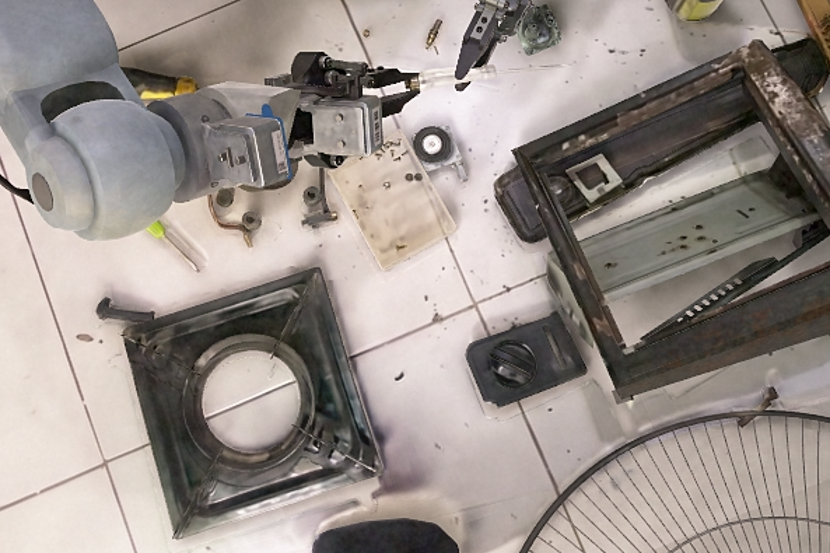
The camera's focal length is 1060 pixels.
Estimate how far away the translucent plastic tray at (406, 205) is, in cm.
111.0
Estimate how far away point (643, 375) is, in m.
0.941
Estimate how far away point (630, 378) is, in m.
0.943
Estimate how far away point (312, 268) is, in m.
1.104
